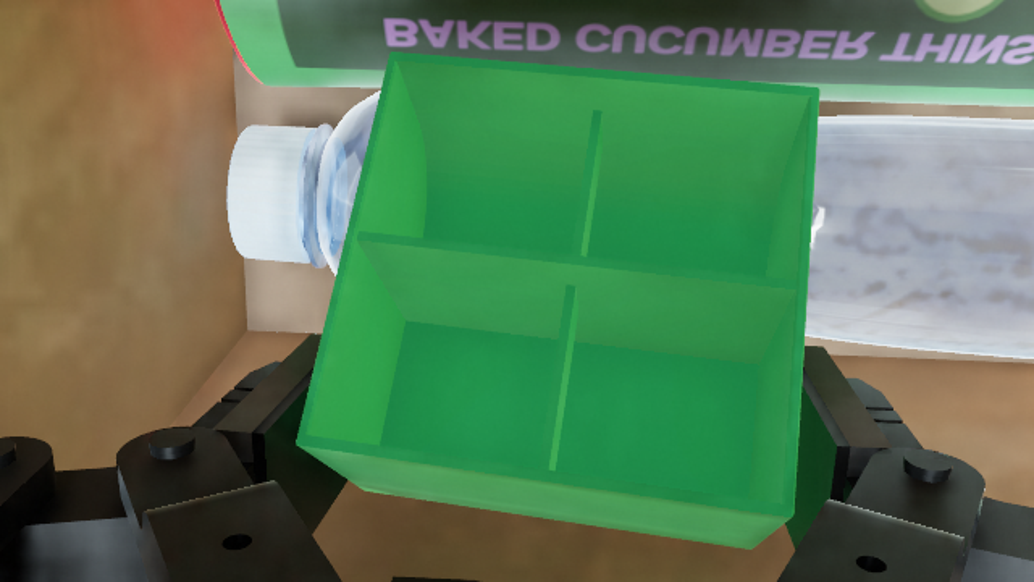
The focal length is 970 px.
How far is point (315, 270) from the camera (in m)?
0.286
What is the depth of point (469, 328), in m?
0.167
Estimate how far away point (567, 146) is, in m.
0.161
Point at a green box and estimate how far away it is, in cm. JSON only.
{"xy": [487, 309], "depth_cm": 15.6}
